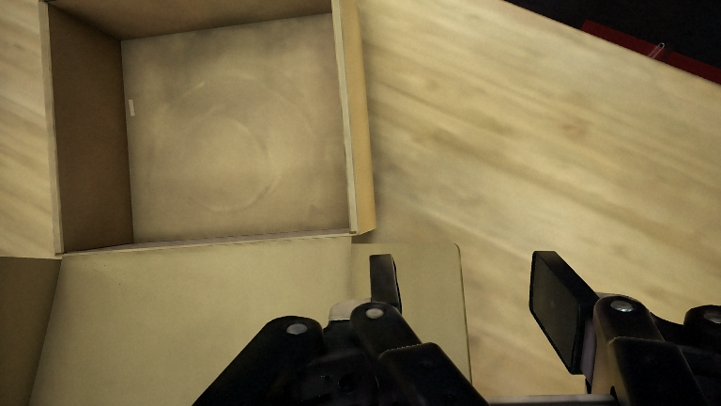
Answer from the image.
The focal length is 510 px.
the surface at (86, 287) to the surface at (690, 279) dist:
0.346 meters.
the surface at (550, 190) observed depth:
0.315 meters.
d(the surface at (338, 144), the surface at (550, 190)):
0.136 meters.
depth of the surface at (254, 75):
0.341 meters.
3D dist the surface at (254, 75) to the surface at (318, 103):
0.048 meters.
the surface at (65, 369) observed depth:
0.262 meters.
